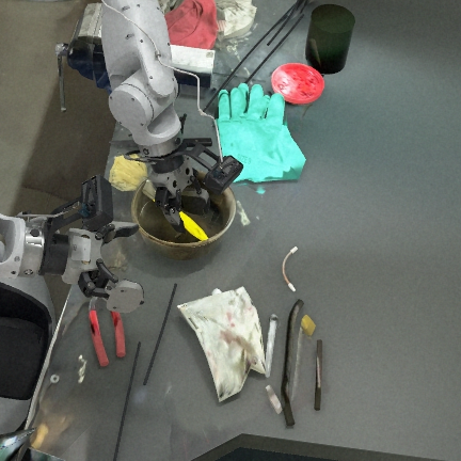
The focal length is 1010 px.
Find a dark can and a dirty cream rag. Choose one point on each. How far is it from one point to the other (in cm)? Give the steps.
Dark can: at (336, 20), depth ≈ 202.8 cm
Dirty cream rag: at (239, 20), depth ≈ 212.0 cm
Difference across the image ≈ 19.5 cm
Depth difference = 212.0 - 202.8 = 9.2 cm
Total distance = √(difference across the image² + depth difference²) = √(19.5² + 9.2²) = 21.6 cm
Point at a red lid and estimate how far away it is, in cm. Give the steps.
Location: (298, 85)
Opposite edges: (272, 83), (324, 83)
Apparent size = 324 - 272 = 52 px
True size ≈ 10.6 cm
Distance = focal length × true size / apparent size = 1010 × 10.6 / 52 = 205.9 cm
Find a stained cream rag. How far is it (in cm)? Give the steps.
Location: (209, 317)
Opposite edges: (203, 350), (260, 324)
Apparent size = √((260 - 203)² + (350 - 324)²) = 63 px
True size ≈ 10.6 cm
Distance = focal length × true size / apparent size = 1010 × 10.6 / 63 = 169.9 cm
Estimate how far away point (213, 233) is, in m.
1.794
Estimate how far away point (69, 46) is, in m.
1.922
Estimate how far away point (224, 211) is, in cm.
179.3
